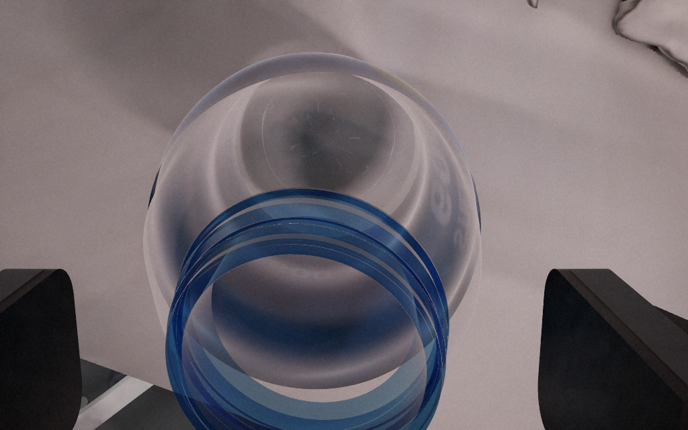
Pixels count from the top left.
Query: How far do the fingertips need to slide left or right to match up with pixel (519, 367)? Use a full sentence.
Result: The horizontal offset in the image from the tool tip to pixel (519, 367) is 0.083 m right.
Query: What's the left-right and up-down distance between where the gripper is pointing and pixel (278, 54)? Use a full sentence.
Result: In the plane at right angles to the fingers, the tool must move to align with pixel (278, 54) by 0.021 m left and 0.033 m up.
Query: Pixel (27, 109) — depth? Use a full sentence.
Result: Relative to the camera, pixel (27, 109) sits at a depth of 0.289 m.
